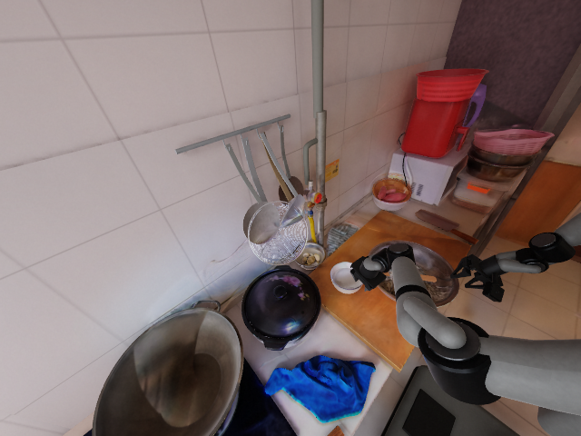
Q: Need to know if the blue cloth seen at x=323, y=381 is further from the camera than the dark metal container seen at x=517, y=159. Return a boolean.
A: False
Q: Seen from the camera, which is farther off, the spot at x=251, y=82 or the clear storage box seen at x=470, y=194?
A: clear storage box seen at x=470, y=194
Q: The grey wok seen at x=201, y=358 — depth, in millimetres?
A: 673
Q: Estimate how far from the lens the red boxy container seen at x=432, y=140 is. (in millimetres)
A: 1133
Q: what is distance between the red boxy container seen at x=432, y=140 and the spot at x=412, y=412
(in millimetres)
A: 1326
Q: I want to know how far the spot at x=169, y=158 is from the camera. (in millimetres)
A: 501
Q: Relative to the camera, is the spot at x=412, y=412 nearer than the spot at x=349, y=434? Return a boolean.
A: False
